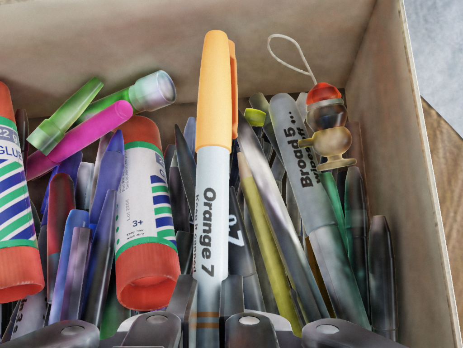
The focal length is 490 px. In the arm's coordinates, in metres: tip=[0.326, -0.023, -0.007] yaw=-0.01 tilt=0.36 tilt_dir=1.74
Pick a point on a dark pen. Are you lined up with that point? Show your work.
Dark pen: at (377, 244)
Going straight down, the gripper lands at: (219, 303)
Gap right in the image ≈ 0.062 m
Gap up in the image ≈ 0.023 m
Image right, in the arm's axes = (cos(yaw), sin(yaw)) = (cos(-0.01), sin(-0.01)) = (1.000, -0.010)
Image up, in the arm's axes = (-sin(yaw), cos(yaw)) = (0.010, 1.000)
Move = gap right × image right + gap up × image up = 0.062 × (1.000, -0.010) + 0.023 × (0.010, 1.000) = (0.062, 0.022) m
New position = tip + move = (0.326, -0.023) + (0.062, 0.022) = (0.388, -0.001) m
Distance to move = √(0.062² + 0.022²) = 0.066 m
Lined up (within 0.02 m)? 0.066 ≥ 0.02, so no
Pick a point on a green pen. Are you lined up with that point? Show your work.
Green pen: at (54, 128)
Going straight down, the gripper lands at: (219, 303)
Gap right in the image ≈ -0.080 m
Gap up in the image ≈ 0.079 m
Image right, in the arm's axes = (cos(yaw), sin(yaw)) = (cos(-0.01), sin(-0.01)) = (1.000, -0.010)
Image up, in the arm's axes = (-sin(yaw), cos(yaw)) = (0.010, 1.000)
Move = gap right × image right + gap up × image up = -0.080 × (1.000, -0.010) + 0.079 × (0.010, 1.000) = (-0.079, 0.080) m
New position = tip + move = (0.326, -0.023) + (-0.079, 0.080) = (0.247, 0.057) m
Distance to move = √((-0.079)² + 0.080²) = 0.112 m
Lined up (within 0.02 m)? 0.112 ≥ 0.02, so no
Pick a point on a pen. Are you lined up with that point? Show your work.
Pen: at (98, 292)
Going straight down, the gripper lands at: (219, 303)
Gap right in the image ≈ -0.050 m
Gap up in the image ≈ 0.004 m
Image right, in the arm's axes = (cos(yaw), sin(yaw)) = (cos(-0.01), sin(-0.01)) = (1.000, -0.010)
Image up, in the arm's axes = (-sin(yaw), cos(yaw)) = (0.010, 1.000)
Move = gap right × image right + gap up × image up = -0.050 × (1.000, -0.010) + 0.004 × (0.010, 1.000) = (-0.050, 0.005) m
New position = tip + move = (0.326, -0.023) + (-0.050, 0.005) = (0.276, -0.018) m
Distance to move = √((-0.050)² + 0.005²) = 0.050 m
Lined up (within 0.02 m)? 0.050 ≥ 0.02, so no
